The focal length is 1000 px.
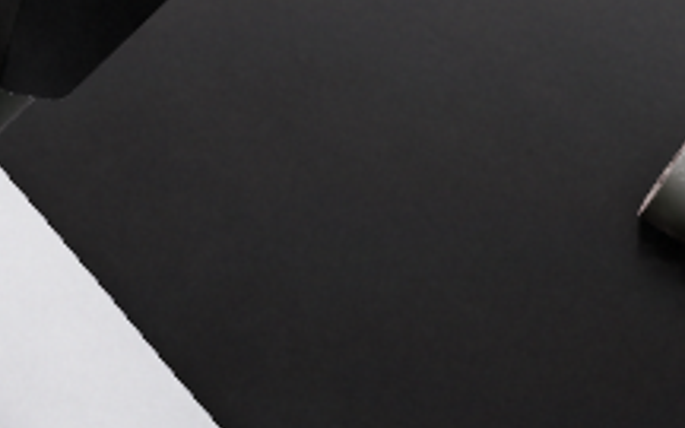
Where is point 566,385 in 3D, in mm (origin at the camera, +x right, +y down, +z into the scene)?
(69, 53, 310)

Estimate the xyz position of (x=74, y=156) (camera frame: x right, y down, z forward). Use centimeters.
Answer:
(-8.5, -1.8, 31.4)

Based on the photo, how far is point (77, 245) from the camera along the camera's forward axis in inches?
11.57

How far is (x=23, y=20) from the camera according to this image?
0.128 m

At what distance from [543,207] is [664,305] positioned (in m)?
0.053

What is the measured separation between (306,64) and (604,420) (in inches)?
6.45

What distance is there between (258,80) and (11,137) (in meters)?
0.090

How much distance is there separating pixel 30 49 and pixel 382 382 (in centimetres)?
18.4

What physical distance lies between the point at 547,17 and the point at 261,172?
6.63 inches

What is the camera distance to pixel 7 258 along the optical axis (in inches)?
10.93

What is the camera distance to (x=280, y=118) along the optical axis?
0.350 meters

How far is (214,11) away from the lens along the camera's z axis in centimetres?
37.6

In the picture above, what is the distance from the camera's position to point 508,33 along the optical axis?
41.7 centimetres

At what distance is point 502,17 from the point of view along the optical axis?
0.423 metres

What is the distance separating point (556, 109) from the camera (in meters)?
0.394

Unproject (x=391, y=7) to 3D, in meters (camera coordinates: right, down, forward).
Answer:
(0.020, -0.084, 0.407)

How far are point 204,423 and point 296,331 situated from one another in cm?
4.5

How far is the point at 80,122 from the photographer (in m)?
0.324
